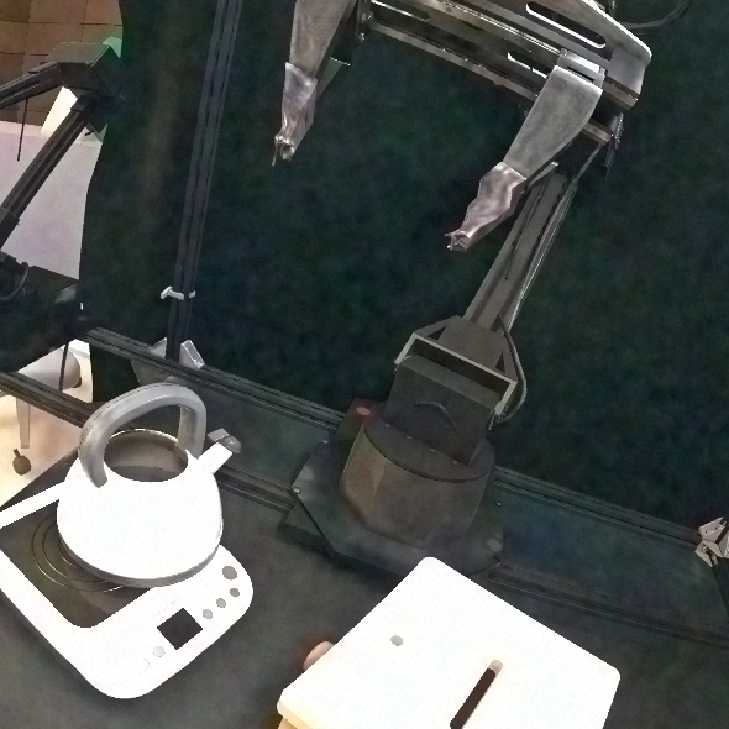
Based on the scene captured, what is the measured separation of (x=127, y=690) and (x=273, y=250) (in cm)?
46.8

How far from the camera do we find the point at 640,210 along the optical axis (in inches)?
21.91

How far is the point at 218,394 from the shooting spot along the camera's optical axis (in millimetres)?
672

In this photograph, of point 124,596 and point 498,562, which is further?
point 498,562

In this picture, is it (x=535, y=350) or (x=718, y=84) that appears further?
(x=535, y=350)

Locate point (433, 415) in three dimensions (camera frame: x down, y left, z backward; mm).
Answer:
(43, -58, -484)

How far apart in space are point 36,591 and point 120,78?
53.6cm

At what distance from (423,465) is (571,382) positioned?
0.250 m

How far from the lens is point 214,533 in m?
0.382

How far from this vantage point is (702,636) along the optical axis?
0.484 meters

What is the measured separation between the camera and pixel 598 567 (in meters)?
0.563

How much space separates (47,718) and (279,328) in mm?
482

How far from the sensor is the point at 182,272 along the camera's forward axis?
632mm

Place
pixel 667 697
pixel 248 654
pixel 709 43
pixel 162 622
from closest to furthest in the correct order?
pixel 162 622, pixel 248 654, pixel 667 697, pixel 709 43

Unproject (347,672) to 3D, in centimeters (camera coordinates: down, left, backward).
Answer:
(15.1, 0.3, -25.6)

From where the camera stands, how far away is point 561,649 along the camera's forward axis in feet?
0.996

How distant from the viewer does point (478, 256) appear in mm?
640
